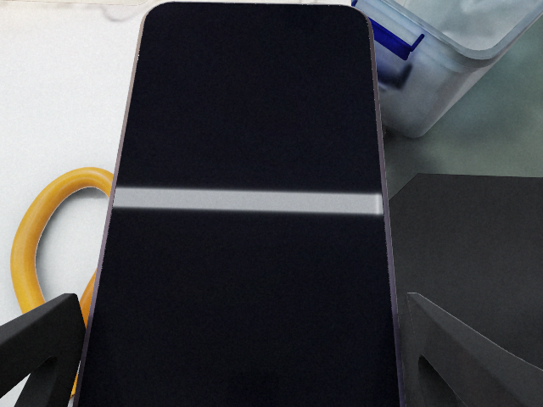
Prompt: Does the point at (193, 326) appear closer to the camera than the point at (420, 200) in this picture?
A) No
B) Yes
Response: B) Yes

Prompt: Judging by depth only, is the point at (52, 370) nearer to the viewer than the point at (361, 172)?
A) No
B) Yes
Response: B) Yes

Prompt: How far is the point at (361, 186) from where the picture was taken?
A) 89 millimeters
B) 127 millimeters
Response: B) 127 millimeters

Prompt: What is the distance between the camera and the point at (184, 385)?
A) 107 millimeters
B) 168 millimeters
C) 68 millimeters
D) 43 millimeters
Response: A) 107 millimeters

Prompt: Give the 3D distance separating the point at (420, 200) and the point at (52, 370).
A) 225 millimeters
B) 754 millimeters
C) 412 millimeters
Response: B) 754 millimeters

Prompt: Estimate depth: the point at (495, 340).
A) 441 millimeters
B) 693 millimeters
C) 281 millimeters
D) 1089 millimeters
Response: B) 693 millimeters

